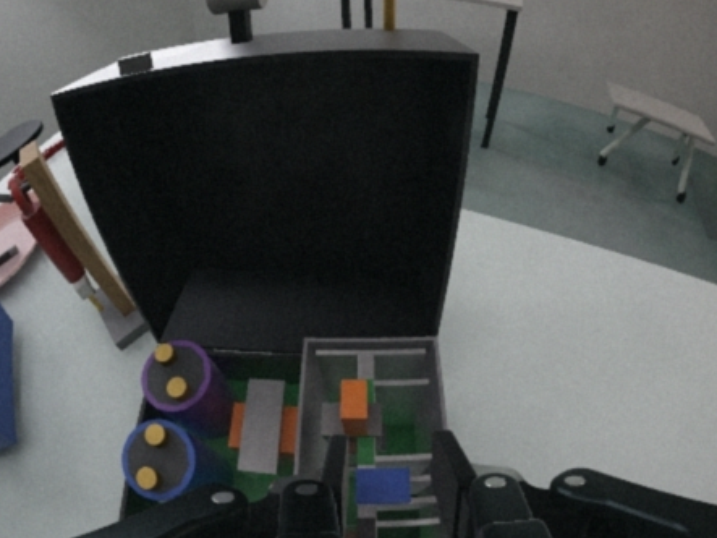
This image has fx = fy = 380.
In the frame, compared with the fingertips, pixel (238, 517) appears lower.
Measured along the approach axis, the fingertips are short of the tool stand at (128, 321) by 15.6cm.
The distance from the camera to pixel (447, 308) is 29.8cm.
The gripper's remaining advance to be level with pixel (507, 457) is 10.6cm.
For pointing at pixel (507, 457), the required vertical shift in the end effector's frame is down.
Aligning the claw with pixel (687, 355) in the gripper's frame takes 28.7cm right and 2.0cm down.
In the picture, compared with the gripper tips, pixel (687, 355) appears higher.
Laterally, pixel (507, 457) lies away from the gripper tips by 8.7cm right.
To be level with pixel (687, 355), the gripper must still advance 13.6cm.
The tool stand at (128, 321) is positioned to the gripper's left.
